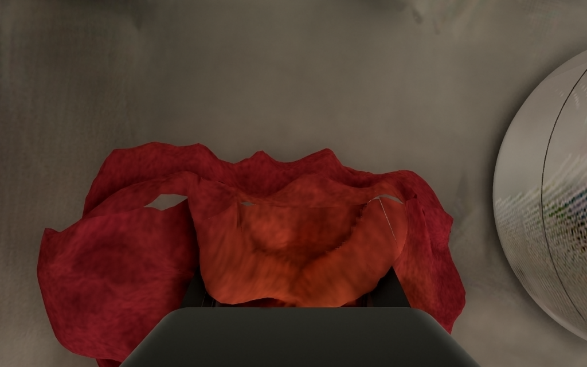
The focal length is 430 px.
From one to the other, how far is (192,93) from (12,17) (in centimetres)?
7.3

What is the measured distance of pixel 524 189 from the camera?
16.1cm

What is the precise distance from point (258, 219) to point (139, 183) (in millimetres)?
33

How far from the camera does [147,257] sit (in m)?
0.107

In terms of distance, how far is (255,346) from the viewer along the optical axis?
0.089 ft

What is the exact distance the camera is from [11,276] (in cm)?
16.8

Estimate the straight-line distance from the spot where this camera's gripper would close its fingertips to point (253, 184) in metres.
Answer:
0.041

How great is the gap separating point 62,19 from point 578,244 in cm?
19.2

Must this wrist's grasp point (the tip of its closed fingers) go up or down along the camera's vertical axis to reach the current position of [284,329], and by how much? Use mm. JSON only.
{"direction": "up", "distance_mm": 17}

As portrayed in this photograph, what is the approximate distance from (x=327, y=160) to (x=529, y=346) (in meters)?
0.139

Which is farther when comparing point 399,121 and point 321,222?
point 399,121

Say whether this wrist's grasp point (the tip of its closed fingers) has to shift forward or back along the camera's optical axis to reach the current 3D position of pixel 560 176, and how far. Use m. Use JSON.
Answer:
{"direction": "forward", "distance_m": 0.028}

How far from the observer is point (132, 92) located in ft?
0.632

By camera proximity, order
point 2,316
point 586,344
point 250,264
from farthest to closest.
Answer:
point 586,344 > point 2,316 > point 250,264

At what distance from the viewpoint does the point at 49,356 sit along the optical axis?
0.626 feet

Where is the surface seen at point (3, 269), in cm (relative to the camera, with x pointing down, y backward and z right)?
(3.3, -16.4, -11.1)

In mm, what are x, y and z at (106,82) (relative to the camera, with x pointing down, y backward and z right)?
(-43, -183, -80)

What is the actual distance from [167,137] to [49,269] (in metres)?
0.097

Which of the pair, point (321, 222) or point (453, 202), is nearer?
point (321, 222)

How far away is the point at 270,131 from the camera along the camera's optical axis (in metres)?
0.196

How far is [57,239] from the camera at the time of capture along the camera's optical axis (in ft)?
0.358

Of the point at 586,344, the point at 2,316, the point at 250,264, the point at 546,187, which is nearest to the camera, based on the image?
the point at 250,264

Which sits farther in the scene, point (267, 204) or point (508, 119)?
point (508, 119)

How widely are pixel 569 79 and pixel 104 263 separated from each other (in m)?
0.168

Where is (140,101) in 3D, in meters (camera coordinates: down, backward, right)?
(-0.037, -0.194, -0.069)

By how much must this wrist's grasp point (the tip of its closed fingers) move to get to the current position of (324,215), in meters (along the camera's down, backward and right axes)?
(-0.019, -0.002, 0.008)

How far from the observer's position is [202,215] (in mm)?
104
